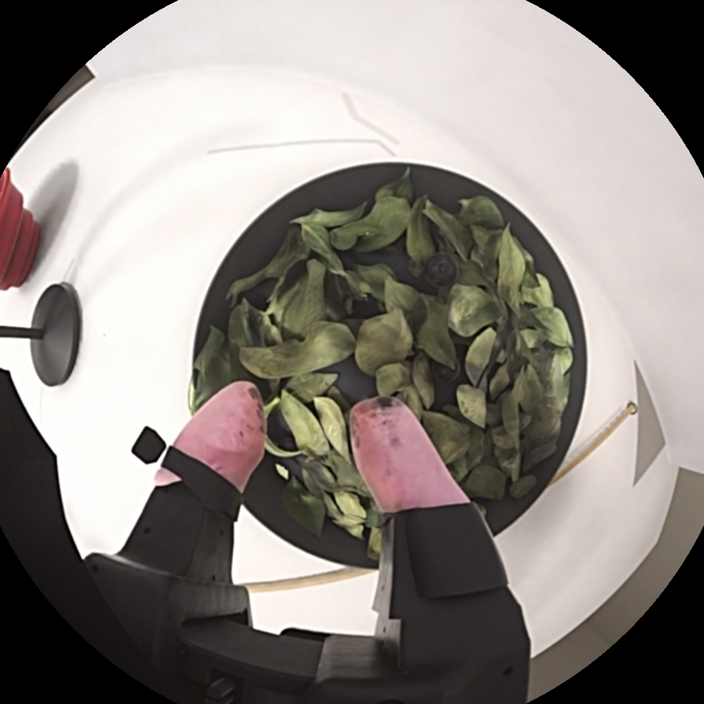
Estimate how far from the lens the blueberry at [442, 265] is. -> 4.6 in
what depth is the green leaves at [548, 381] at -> 5.7 in
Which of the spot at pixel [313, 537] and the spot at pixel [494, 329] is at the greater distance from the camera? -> the spot at pixel [494, 329]
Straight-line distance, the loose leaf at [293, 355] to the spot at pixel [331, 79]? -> 8.7 in
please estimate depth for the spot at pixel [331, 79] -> 5.4 in
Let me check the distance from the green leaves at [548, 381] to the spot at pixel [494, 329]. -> 2.2 in
